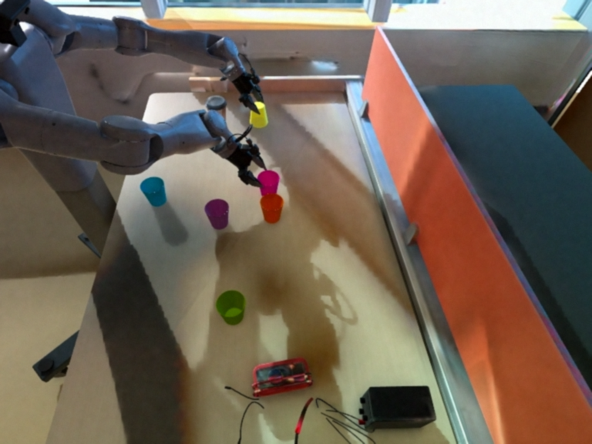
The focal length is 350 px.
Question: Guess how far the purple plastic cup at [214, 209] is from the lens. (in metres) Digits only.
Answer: 1.161

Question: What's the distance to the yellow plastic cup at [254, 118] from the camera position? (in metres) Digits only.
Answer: 1.442

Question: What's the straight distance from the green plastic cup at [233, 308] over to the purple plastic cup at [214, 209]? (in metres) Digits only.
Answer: 0.348

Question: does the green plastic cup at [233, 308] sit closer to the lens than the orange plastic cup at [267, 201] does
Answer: yes

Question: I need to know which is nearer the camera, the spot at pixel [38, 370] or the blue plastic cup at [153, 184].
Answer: blue plastic cup at [153, 184]

